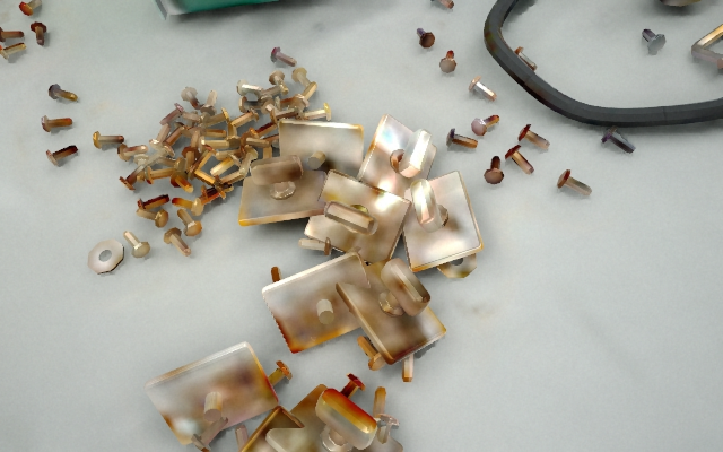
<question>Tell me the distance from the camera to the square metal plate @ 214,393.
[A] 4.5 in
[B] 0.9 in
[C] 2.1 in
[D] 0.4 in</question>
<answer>A</answer>
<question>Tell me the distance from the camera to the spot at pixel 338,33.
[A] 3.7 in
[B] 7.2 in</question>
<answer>B</answer>
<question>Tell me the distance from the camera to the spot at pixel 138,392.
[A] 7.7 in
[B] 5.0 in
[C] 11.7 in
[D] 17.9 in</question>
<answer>B</answer>
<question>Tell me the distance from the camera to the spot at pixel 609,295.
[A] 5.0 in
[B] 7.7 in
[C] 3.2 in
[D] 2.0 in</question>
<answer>A</answer>
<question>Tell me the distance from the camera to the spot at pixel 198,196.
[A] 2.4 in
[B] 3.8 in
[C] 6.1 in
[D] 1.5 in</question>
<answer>C</answer>
